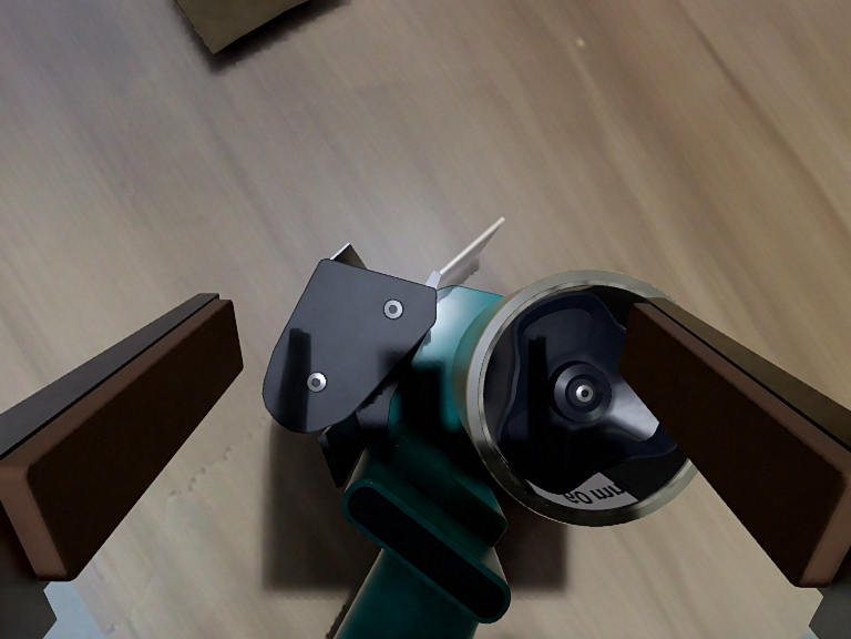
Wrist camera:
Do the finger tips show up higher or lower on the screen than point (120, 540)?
Higher

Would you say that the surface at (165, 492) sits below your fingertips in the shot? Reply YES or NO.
YES

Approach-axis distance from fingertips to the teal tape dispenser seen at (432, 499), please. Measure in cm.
Approx. 5.3 centimetres

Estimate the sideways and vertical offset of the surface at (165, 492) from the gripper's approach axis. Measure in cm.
12.9 centimetres to the left, then 12.4 centimetres down

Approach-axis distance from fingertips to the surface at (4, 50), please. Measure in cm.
Approx. 17.8 centimetres

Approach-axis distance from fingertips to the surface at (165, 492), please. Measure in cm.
Approx. 8.6 centimetres

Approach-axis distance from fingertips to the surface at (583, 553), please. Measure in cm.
Approx. 7.8 centimetres

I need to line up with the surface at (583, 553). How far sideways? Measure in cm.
7.7 centimetres to the right

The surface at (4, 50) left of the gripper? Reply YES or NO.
YES

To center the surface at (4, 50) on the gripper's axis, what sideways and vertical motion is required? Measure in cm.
21.5 centimetres to the left, then 7.7 centimetres up

